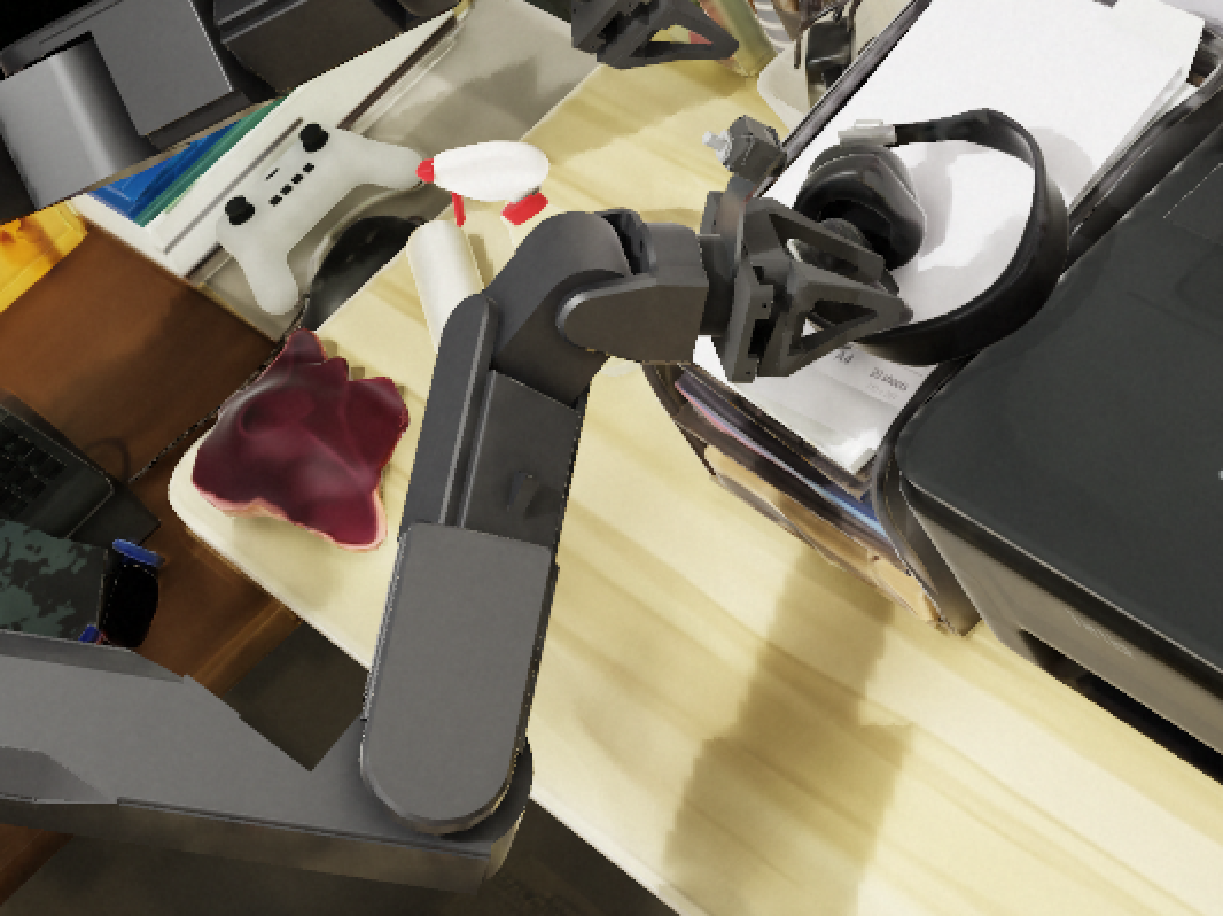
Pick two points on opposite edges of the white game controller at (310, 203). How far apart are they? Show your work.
Physical size ≈ 13.7 cm
Edge pixels: (243, 271), (374, 140)
Apparent size = √((374 - 243)² + (271 - 140)²) = 185 px
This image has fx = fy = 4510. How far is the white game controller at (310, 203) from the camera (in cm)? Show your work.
Depth = focal length × physical size / apparent size = 4510 × 13.7 / 185 = 334.0 cm
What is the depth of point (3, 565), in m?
3.179
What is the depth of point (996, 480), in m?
2.526
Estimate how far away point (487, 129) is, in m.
3.311
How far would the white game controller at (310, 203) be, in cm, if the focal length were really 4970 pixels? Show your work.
Depth = focal length × physical size / apparent size = 4970 × 13.7 / 185 = 368.0 cm
